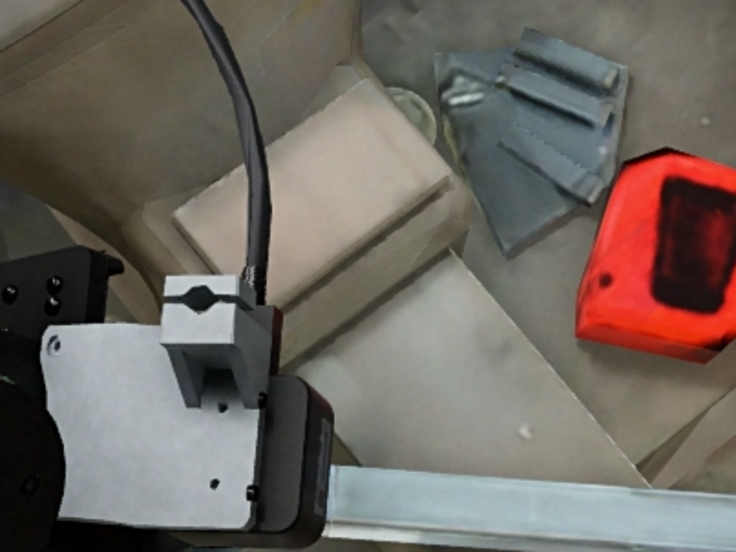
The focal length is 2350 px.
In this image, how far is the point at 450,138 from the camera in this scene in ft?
2.835

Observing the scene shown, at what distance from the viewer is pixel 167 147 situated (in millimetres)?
722

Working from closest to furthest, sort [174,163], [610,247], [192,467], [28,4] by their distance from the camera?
[192,467] < [28,4] < [174,163] < [610,247]

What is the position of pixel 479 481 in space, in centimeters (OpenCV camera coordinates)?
(3.3, 6.1, 70.6)

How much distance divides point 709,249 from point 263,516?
287 millimetres

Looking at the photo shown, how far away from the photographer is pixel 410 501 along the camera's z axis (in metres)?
0.703

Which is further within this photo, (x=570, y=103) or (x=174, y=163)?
(x=570, y=103)

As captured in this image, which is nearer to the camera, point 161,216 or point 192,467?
point 192,467

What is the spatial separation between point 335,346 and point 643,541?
114 mm

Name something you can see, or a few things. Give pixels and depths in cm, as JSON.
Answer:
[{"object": "red tape measure", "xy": [707, 238], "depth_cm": 83.2}, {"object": "grey metal bar", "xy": [610, 512], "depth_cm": 70.5}, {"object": "grey metal bracket", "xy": [543, 94], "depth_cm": 86.5}]

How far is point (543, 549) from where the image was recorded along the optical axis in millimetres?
713

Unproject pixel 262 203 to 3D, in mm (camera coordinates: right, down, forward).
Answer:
(-28, -19, 626)

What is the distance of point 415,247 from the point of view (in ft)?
2.428

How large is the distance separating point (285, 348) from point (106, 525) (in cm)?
11.9

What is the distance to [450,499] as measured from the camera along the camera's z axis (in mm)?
704

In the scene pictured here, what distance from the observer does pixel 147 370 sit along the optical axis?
0.606 meters

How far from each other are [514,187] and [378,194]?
13.3cm

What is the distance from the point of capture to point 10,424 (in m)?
0.526
